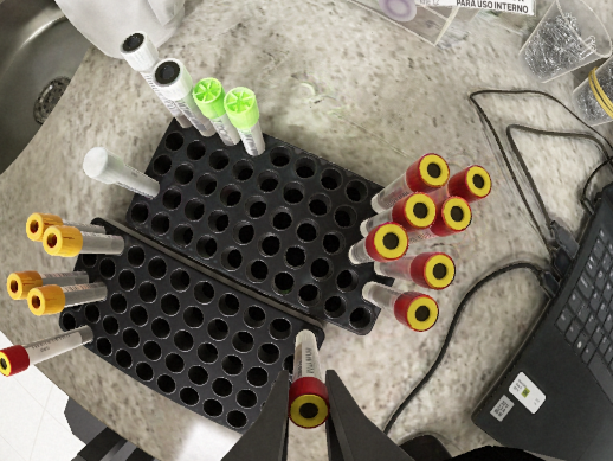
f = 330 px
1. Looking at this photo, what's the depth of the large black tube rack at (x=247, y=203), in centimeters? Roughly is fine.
Somewhere near 21cm.
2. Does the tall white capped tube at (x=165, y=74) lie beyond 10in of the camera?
No
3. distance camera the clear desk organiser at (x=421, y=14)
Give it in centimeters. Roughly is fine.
About 22cm.
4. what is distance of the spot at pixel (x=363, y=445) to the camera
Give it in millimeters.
I'd say 70mm.
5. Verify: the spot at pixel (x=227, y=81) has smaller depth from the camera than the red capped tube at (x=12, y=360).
No
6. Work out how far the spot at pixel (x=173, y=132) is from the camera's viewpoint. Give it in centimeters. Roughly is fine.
21cm from the camera.
